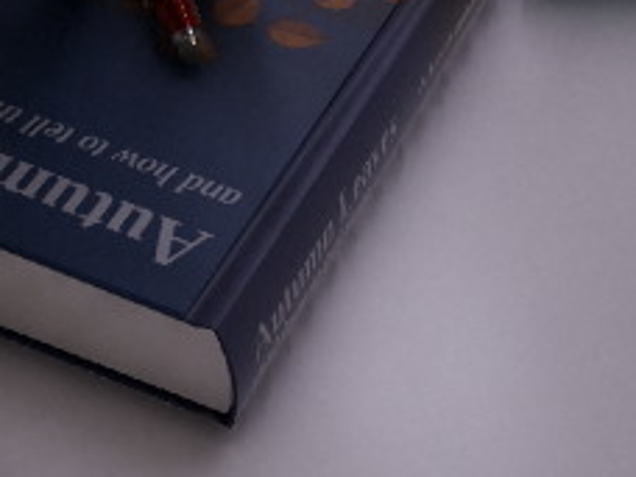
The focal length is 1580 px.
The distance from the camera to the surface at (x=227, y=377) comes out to 0.444 m.
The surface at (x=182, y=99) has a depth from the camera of 0.488 m.
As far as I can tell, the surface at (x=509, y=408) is 0.472 m from the camera.
